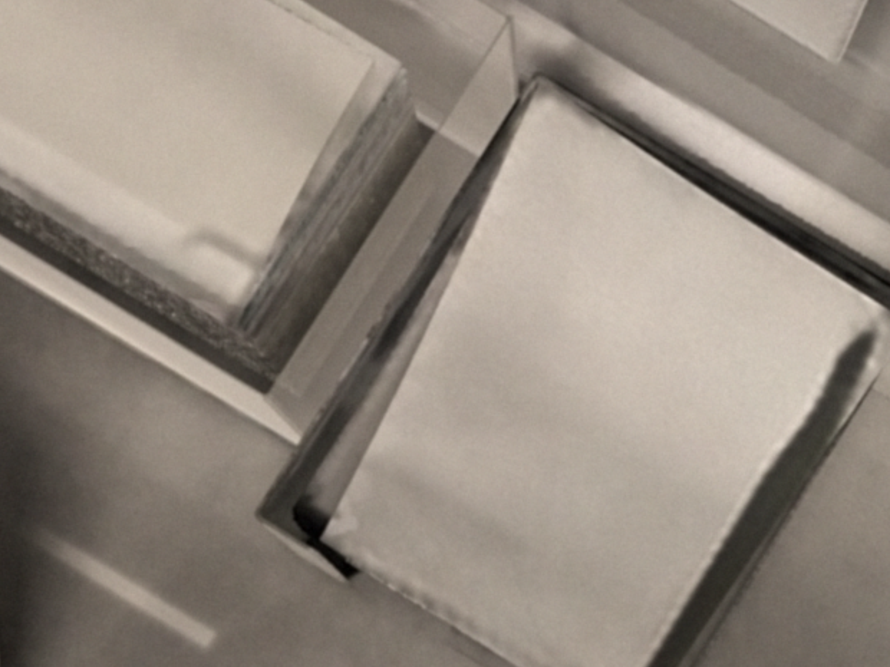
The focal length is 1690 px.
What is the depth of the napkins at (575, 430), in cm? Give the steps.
Physical size: about 15.5 cm
Endpoints: (449, 622), (724, 205)
Apparent size = sqrt((724 - 449)^2 + (622 - 205)^2) = 500 px
Depth = focal length * physical size / apparent size = 1690 * 15.5 / 500 = 52.4 cm
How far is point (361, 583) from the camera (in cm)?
61.6
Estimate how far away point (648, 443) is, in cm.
53.3
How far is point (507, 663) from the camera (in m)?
0.618
